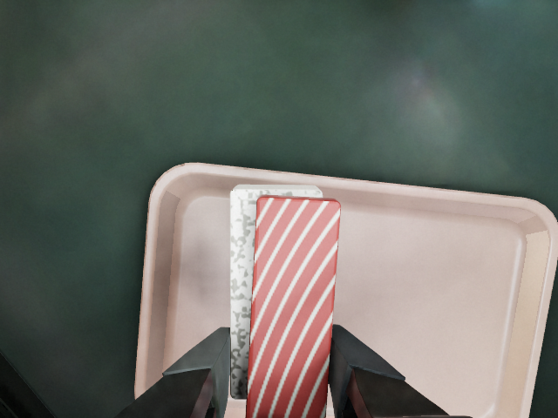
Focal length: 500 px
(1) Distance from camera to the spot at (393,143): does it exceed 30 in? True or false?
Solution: False.
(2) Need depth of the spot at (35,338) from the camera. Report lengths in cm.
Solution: 28.2 cm or so.
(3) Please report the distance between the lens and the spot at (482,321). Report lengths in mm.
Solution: It's roughly 285 mm from the lens.
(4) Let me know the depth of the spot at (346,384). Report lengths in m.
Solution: 0.148 m, roughly.
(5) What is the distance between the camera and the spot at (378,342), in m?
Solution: 0.285 m from the camera.
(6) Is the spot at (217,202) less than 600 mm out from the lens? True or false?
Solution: True.
